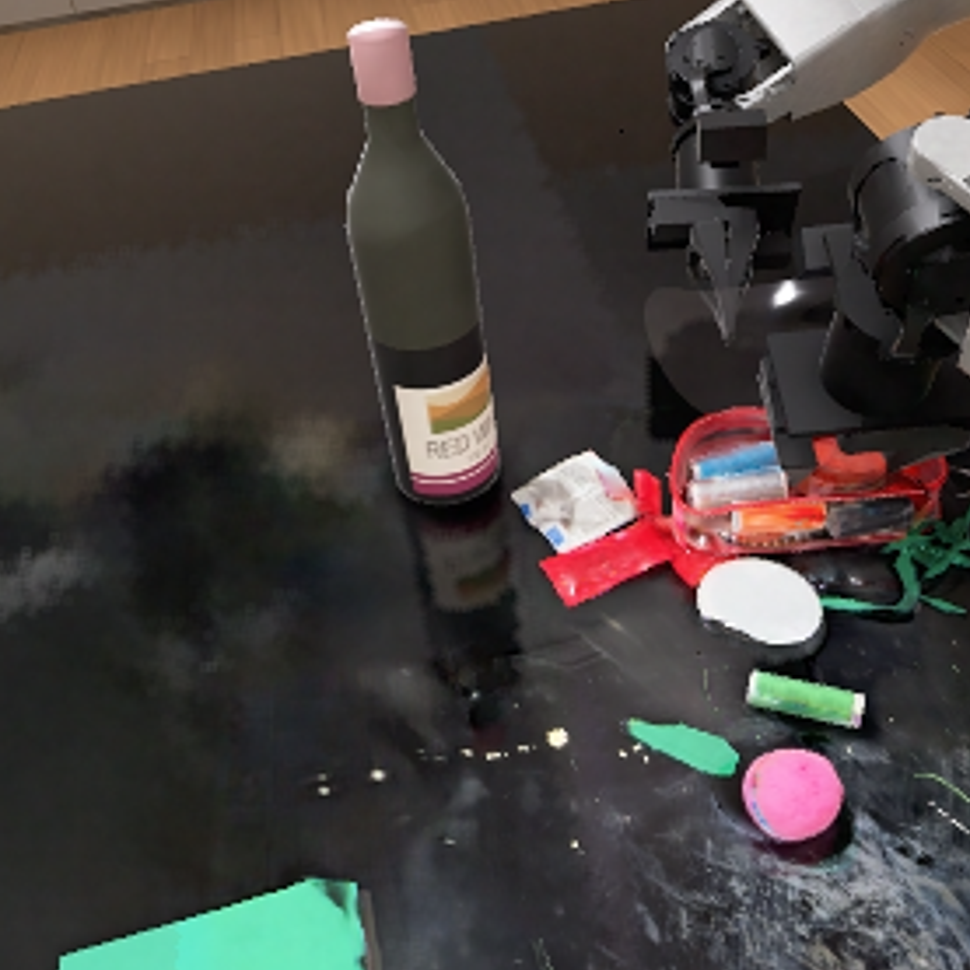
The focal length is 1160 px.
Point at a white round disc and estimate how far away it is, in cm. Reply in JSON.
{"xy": [740, 590], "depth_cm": 65.5}
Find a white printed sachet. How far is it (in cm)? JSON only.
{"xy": [590, 513], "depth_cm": 71.9}
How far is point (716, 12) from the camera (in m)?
0.87
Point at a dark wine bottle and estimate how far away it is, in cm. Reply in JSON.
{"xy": [449, 383], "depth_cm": 68.1}
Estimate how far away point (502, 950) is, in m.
0.52
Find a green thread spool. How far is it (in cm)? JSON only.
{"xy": [814, 705], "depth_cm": 58.3}
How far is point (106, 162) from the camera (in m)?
1.19
